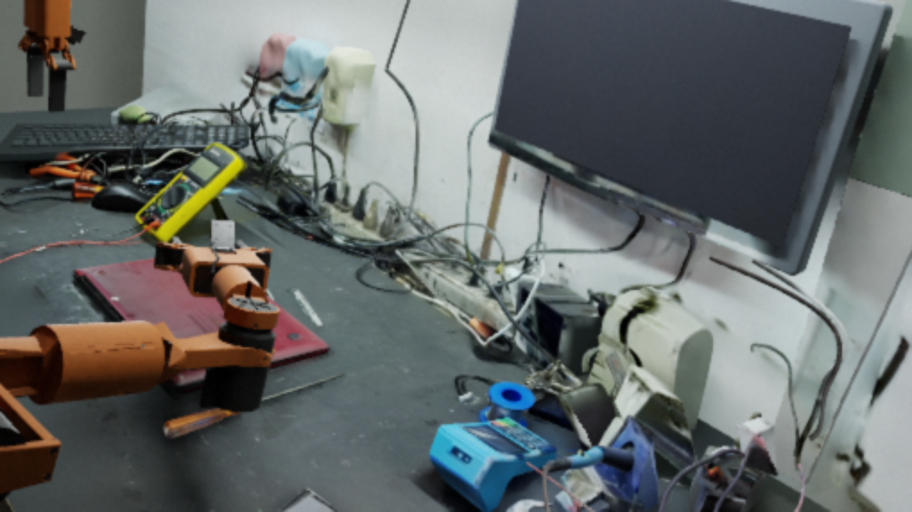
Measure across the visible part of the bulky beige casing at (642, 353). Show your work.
Physical size ≈ 14.0 cm
Opposite edges: (600, 345), (709, 366)
Size in the image = sqrt((709 - 600)^2 + (366 - 345)^2) = 111 px
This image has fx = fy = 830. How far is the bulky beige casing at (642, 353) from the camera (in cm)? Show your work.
Depth = focal length * physical size / size in the image = 830 * 14.0 / 111 = 104.7 cm
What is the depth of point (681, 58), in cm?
100.0
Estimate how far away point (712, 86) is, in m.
0.98
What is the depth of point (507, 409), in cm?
100.8
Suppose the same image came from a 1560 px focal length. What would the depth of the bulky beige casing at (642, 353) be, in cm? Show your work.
Depth = focal length * physical size / size in the image = 1560 * 14.0 / 111 = 196.8 cm
